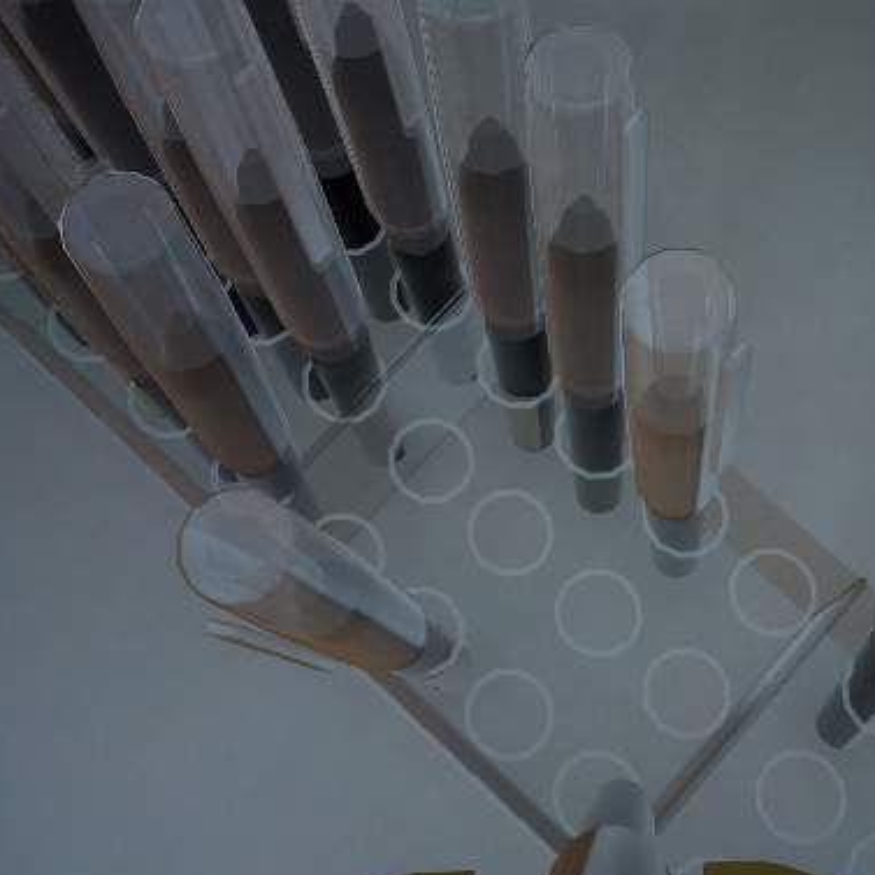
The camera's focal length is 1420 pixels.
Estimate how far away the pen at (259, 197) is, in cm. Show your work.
Real size ≈ 1.1 cm
Edge pixels: (223, 215), (315, 171)
Apparent size = √((315 − 223)² + (215 − 171)²) = 102 px
Depth = focal length × real size ÷ apparent size = 1420 × 1.1 ÷ 102 = 15.3 cm
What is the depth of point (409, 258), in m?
0.21
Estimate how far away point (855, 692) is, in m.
0.21
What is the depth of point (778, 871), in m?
0.09
